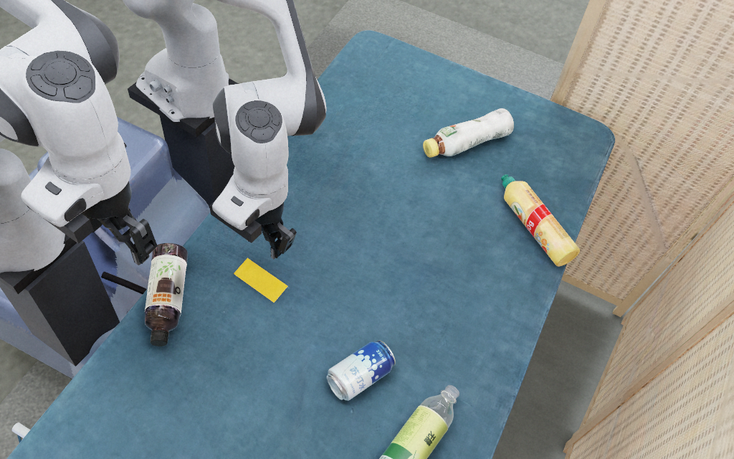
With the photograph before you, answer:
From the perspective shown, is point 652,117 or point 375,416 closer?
point 375,416

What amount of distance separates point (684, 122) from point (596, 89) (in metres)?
0.219

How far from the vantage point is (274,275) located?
1371mm

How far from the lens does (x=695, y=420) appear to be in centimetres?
117.4

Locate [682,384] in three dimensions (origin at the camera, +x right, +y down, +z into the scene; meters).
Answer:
(0.605, 0.297, 1.325)

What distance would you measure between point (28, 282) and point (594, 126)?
51.48 inches

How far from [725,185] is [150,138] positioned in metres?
1.373

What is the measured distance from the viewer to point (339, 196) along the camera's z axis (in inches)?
58.98

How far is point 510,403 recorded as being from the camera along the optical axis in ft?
4.144

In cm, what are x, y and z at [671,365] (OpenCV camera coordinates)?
(63.5, 28.3, 143.8)

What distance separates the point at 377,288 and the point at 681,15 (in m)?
0.858

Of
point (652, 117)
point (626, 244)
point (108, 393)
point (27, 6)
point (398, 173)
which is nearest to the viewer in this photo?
point (27, 6)

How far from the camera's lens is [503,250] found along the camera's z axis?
145.5 cm

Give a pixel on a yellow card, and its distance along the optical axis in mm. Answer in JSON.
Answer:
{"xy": [259, 279], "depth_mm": 1361}

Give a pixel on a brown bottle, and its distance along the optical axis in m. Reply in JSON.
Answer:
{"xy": [173, 259], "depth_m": 1.301}

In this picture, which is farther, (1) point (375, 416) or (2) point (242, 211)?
(1) point (375, 416)

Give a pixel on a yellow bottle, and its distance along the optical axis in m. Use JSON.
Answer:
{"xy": [556, 242], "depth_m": 1.415}

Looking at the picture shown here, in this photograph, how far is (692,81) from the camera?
1545 mm

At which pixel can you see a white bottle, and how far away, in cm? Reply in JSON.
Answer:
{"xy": [487, 123], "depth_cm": 157.9}

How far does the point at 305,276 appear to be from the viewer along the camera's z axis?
1.376 metres

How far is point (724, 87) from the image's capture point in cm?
152.0
